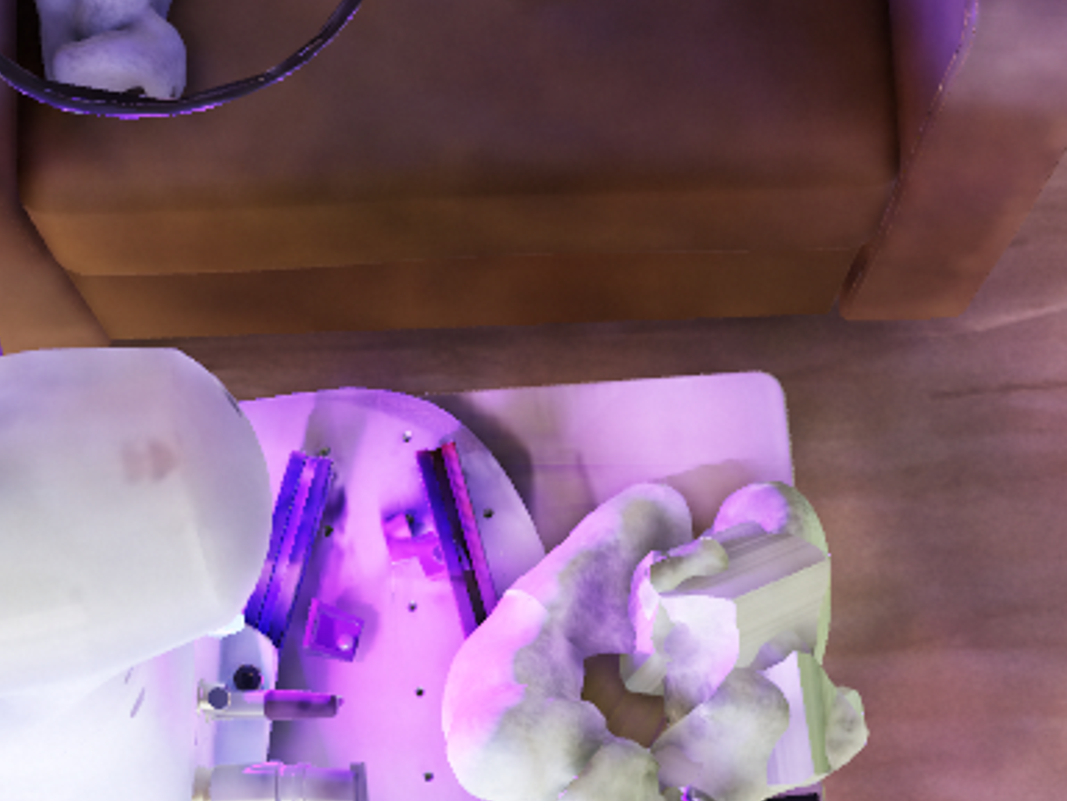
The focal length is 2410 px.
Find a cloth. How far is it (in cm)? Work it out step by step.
Location: (732, 693)
Edges: (464, 784), (830, 572)
Size in pixels = √((830 - 464)² + (784 - 572)²) = 423 px
Real size ≈ 20.0 cm
Depth = focal length · real size / size in pixels = 2410 · 20.0 / 423 = 113.9 cm
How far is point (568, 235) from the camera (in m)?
1.635
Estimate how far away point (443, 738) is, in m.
1.173
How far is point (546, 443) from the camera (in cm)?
120.8
